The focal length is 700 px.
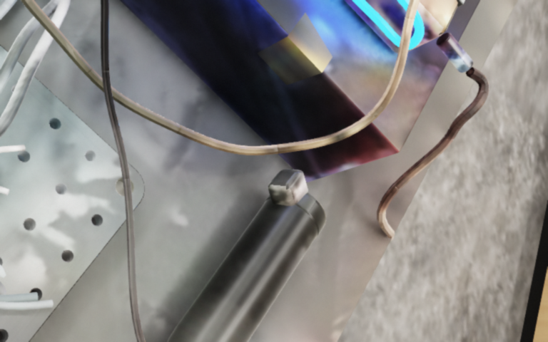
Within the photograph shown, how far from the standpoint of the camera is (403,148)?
54.7 cm

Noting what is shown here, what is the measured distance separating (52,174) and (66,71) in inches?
2.68

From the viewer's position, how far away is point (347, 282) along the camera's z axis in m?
0.487

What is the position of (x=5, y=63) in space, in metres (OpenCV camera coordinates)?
(-0.130, -0.052, 0.336)

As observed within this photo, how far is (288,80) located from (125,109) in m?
0.100

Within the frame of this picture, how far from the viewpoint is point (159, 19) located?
42.6cm

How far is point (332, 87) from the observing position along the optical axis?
0.396 metres

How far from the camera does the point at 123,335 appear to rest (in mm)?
389

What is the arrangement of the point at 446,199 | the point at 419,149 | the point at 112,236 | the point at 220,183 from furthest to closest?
1. the point at 446,199
2. the point at 419,149
3. the point at 220,183
4. the point at 112,236

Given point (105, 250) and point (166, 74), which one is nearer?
point (105, 250)

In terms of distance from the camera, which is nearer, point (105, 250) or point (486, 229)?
point (105, 250)

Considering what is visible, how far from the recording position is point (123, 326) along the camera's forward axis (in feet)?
1.280

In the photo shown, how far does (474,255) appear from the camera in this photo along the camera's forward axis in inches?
70.00

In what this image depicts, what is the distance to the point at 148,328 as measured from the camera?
39.8cm

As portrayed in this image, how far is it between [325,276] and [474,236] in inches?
55.35

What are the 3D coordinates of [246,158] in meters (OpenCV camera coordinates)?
(-0.018, -0.008, 0.461)

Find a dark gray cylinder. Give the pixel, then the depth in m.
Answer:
(263, 248), 0.410 m

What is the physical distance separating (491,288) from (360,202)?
1.396 m
